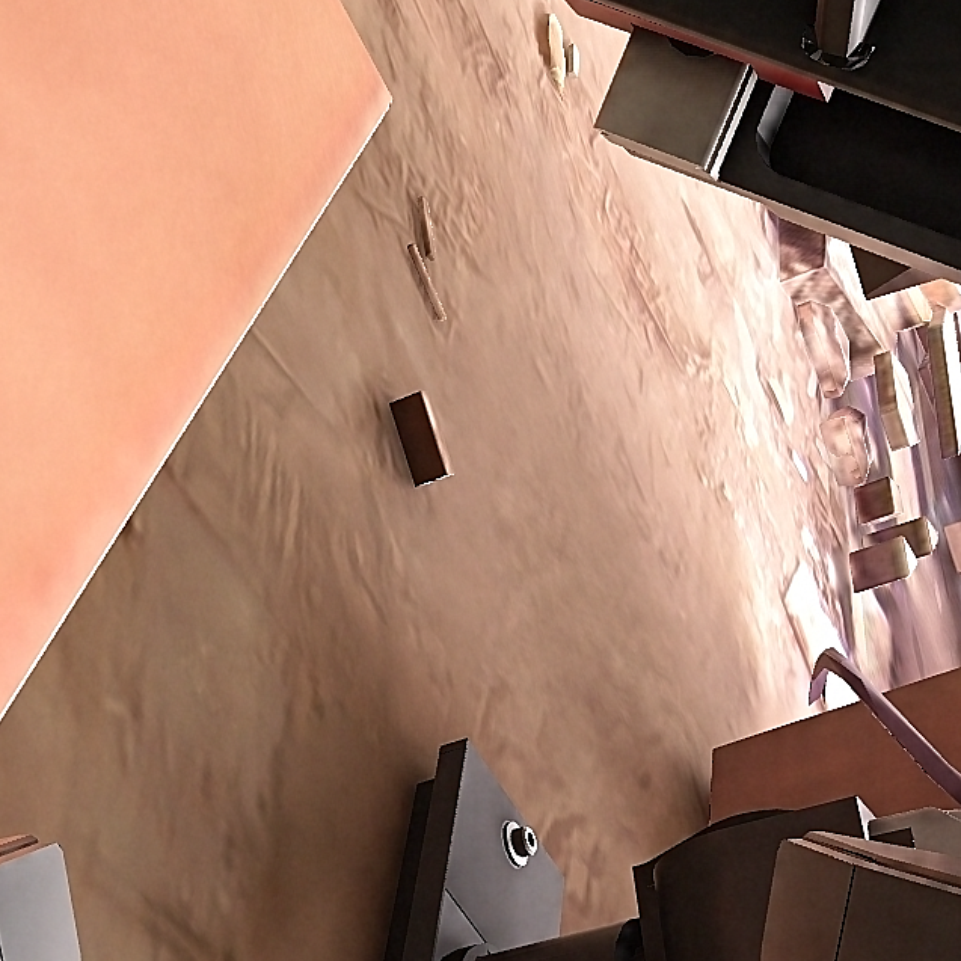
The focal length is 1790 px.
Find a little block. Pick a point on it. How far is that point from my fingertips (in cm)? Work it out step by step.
Where the fingertips would meet: pixel (414, 811), depth ≈ 10.8 cm
Little block: pixel (426, 468), depth ≈ 68.6 cm
Ahead = object depth - fingertip depth = 68.6 - 10.8 = 57.8 cm
Right of the fingertips ≈ -0.2 cm
Down from the fingertips ≈ -0.9 cm
Distance = sqrt(ahead^2 + right^2 + down^2) = sqrt(57.8^2 + (-0.2)^2 + (-0.9)^2) = 57.8 cm
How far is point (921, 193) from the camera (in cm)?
13.8
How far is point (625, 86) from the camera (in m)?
0.132
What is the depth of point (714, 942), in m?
0.466
